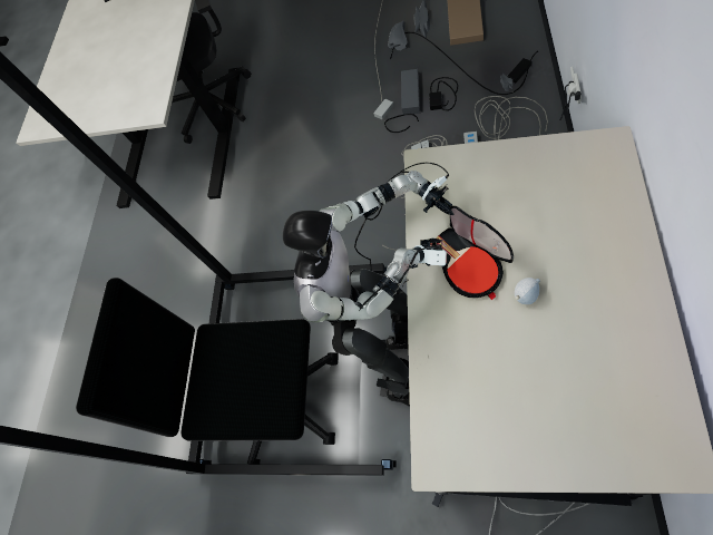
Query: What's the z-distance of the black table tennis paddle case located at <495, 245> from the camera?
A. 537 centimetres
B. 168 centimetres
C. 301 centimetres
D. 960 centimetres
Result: B
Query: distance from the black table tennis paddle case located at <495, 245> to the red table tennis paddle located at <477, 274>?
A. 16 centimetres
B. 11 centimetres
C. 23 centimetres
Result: B
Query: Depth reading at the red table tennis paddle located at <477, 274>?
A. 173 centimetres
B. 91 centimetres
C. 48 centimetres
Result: A
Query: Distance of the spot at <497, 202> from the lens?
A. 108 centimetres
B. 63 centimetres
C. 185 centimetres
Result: C
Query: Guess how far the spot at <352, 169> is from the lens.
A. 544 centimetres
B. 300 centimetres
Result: B
